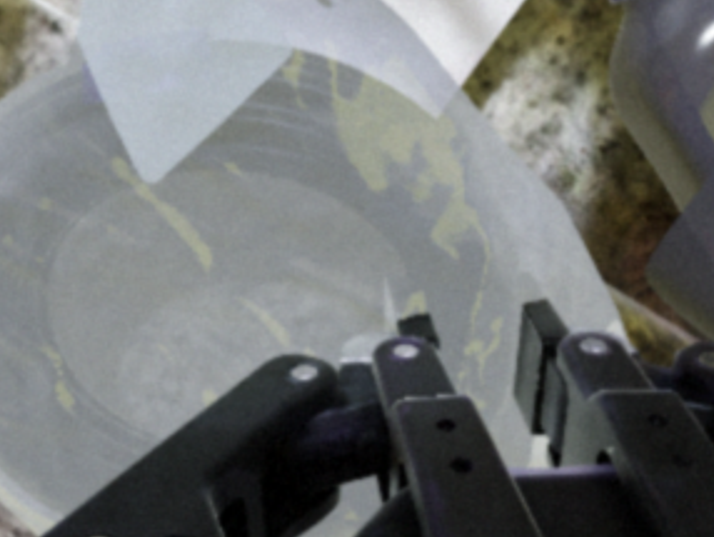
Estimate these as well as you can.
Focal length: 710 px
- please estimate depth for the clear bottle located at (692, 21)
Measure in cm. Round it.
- Roughly 24 cm.
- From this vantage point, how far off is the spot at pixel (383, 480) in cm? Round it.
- Roughly 13 cm.
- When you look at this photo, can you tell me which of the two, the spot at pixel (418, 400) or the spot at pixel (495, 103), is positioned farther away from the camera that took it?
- The spot at pixel (495, 103).
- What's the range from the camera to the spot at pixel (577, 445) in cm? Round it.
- Roughly 11 cm.
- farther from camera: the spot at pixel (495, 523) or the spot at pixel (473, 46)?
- The spot at pixel (473, 46).
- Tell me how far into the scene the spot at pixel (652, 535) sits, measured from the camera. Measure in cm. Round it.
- Roughly 8 cm.
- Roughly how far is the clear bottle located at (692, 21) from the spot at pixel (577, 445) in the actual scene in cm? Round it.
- Roughly 19 cm.
